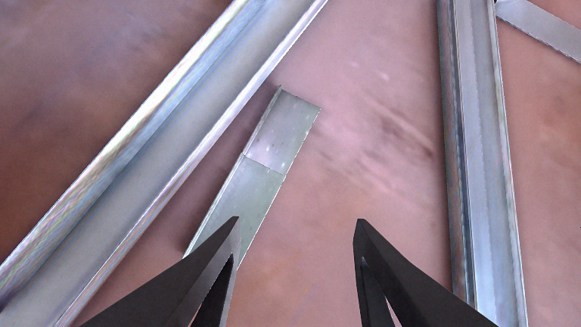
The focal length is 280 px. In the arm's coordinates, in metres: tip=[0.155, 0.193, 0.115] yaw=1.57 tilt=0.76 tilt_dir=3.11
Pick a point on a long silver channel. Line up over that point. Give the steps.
Long silver channel: at (144, 177)
Where the gripper would land: (293, 226)
Gap right in the image ~ -0.102 m
Gap up in the image ~ 0.028 m
Image right, in the arm's axes = (cos(yaw), sin(yaw)) = (cos(1.57), sin(1.57)) = (0.001, 1.000)
Image up, in the arm's axes = (-sin(yaw), cos(yaw)) = (-1.000, 0.001)
Move = gap right * image right + gap up * image up = -0.102 * (0.001, 1.000) + 0.028 * (-1.000, 0.001) = (-0.028, -0.102) m
Goal = tip + move = (0.155, 0.193) + (-0.028, -0.102) = (0.127, 0.091) m
Length of the move = sqrt((-0.028)**2 + (-0.102)**2) = 0.106 m
Lined up to begin with (within 0.02 m)? 0.106 >= 0.02, so no
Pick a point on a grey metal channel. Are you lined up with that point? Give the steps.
Grey metal channel: at (492, 236)
Where the gripper would land: (293, 226)
Gap right in the image ~ 0.132 m
Gap up in the image ~ 0.000 m
Image right, in the arm's axes = (cos(yaw), sin(yaw)) = (cos(1.57), sin(1.57)) = (0.001, 1.000)
Image up, in the arm's axes = (-sin(yaw), cos(yaw)) = (-1.000, 0.001)
Move = gap right * image right + gap up * image up = 0.132 * (0.001, 1.000) + 0.000 * (-1.000, 0.001) = (0.000, 0.132) m
Goal = tip + move = (0.155, 0.193) + (0.000, 0.132) = (0.155, 0.325) m
Length of the move = sqrt(0.000**2 + 0.132**2) = 0.132 m
Lined up (within 0.02 m)? 0.132 >= 0.02, so no
